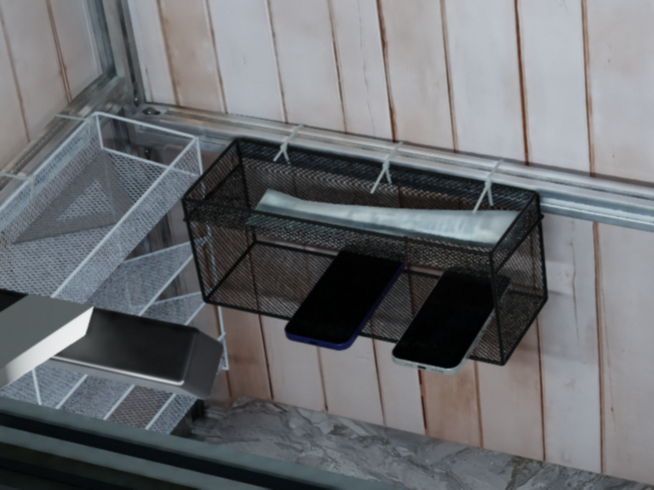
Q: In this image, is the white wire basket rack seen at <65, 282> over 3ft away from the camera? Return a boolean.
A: true
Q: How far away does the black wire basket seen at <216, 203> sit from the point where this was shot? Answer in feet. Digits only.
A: 7.4
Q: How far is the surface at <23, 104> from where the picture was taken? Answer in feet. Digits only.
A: 7.5
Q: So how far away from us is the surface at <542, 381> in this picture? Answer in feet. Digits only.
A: 8.0
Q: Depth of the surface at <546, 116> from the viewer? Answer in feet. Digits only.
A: 7.3
